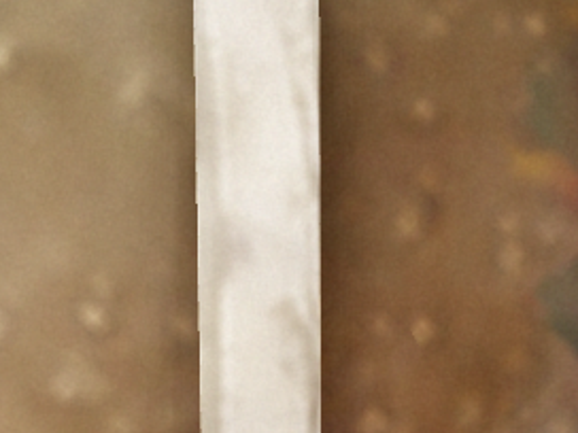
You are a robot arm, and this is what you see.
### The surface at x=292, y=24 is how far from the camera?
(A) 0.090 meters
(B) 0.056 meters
(A) 0.090 meters

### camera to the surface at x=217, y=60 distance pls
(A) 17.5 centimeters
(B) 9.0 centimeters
(B) 9.0 centimeters

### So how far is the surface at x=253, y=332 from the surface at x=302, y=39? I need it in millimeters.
28 millimeters.

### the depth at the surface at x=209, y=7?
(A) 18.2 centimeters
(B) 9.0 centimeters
(B) 9.0 centimeters

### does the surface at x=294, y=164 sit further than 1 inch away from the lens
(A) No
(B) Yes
(B) Yes

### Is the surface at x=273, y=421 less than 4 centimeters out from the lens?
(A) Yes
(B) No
(B) No

